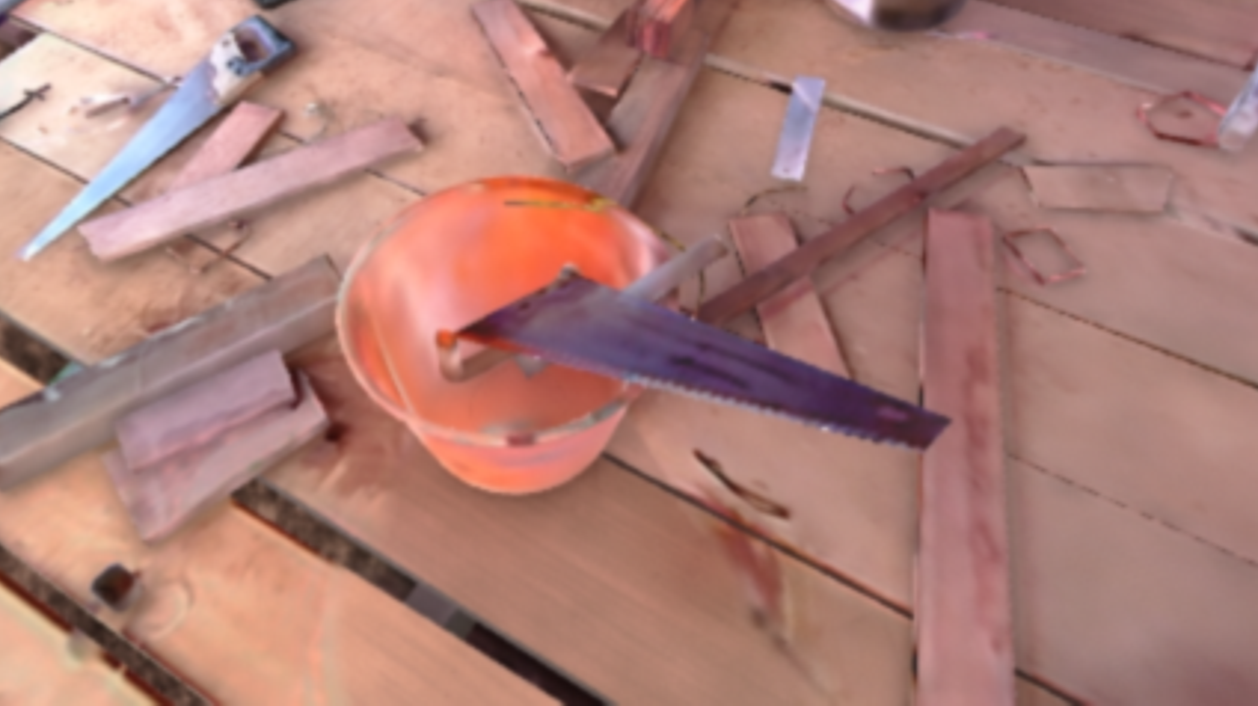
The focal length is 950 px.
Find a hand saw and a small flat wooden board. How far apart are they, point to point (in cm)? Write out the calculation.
Hand saw: at (238, 72), depth ≈ 130.1 cm
Small flat wooden board: at (1123, 185), depth ≈ 109.3 cm
Gap across the image ≈ 109.4 cm
Depth gap = 130.1 - 109.3 = 20.8 cm
Distance = √(gap across the image² + depth gap²) = √(109.4² + 20.8²) = 111.4 cm
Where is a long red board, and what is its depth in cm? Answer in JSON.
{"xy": [965, 470], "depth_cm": 87.2}
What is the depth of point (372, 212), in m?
1.15
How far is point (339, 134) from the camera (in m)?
1.22
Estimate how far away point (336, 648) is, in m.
0.82
